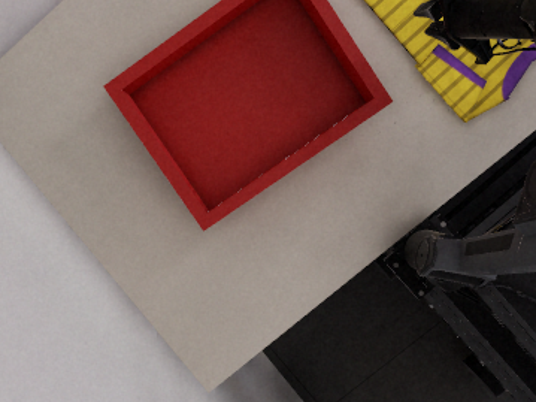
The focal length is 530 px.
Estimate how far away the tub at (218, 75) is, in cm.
85.0
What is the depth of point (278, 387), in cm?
156.7
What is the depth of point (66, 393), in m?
0.582
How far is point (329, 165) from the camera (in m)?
0.935
